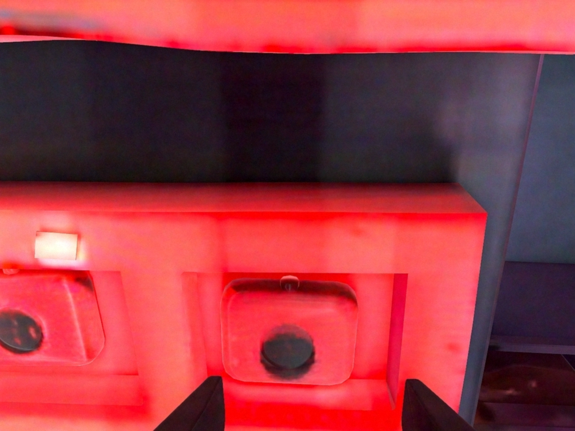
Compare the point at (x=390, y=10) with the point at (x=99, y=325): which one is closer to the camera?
The point at (x=390, y=10)
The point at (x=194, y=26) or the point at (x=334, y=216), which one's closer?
The point at (x=194, y=26)
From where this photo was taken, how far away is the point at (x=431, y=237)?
Around 0.113 m
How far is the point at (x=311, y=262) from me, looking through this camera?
Around 0.117 m
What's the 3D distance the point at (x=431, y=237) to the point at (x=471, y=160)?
Around 0.034 m
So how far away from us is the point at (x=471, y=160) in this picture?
Around 0.131 m
